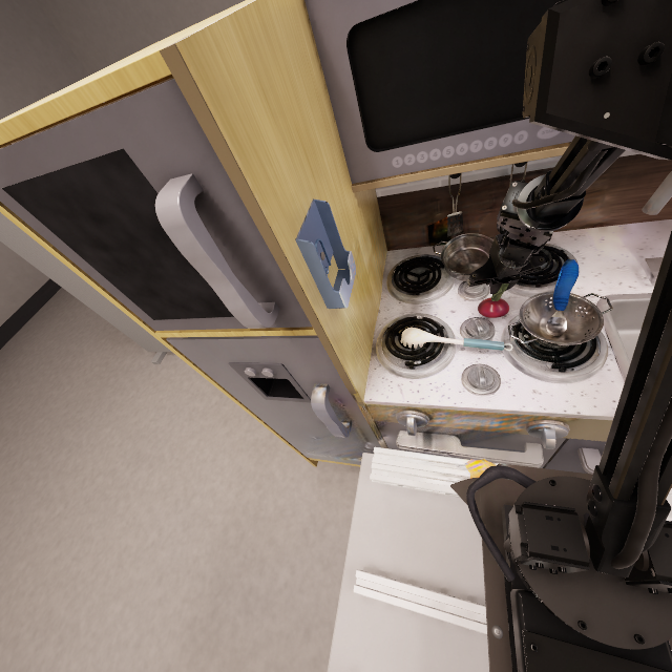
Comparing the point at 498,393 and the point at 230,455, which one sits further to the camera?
the point at 230,455

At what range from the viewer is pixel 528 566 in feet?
0.714

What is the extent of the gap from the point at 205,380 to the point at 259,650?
1.009m

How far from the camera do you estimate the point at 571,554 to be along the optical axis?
0.181 metres

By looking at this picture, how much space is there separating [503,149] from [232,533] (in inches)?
48.36

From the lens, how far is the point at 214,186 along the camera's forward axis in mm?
253

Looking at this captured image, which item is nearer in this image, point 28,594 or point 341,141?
point 341,141

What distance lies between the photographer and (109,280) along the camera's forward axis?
395mm

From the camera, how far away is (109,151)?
0.247 metres

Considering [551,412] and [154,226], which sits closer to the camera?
[154,226]

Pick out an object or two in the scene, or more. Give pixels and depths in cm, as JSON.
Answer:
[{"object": "silver colander", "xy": [532, 328], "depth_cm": 46.2}, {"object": "panel knob", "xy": [541, 433], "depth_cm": 45.4}, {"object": "tap spout", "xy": [658, 200], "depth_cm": 40.1}, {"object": "white pasta spoon", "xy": [418, 336], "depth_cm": 50.4}, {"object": "blue handled spoon", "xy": [561, 292], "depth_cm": 44.4}]

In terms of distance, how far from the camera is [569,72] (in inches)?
3.93

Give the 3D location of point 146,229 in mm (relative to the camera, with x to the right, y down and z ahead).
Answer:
(-191, -107, 308)

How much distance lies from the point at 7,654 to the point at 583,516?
1.726 metres

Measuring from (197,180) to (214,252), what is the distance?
58 mm

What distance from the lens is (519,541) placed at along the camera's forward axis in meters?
0.197

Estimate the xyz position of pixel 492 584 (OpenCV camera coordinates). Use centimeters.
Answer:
(14.7, 23.2, 28.7)

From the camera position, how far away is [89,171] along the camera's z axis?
0.266m
